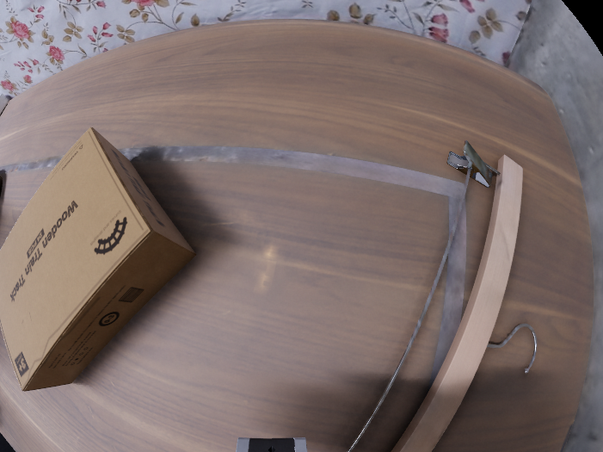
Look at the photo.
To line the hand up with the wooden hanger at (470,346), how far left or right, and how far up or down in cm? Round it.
right by 15, up by 1
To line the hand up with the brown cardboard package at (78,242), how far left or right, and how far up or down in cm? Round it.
left by 14, up by 8
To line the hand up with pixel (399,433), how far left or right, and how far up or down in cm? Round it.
right by 10, down by 6
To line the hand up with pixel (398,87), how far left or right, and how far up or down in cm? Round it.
right by 13, up by 23
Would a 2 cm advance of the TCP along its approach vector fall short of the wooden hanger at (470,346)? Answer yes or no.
Yes.
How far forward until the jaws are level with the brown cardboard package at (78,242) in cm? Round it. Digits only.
8
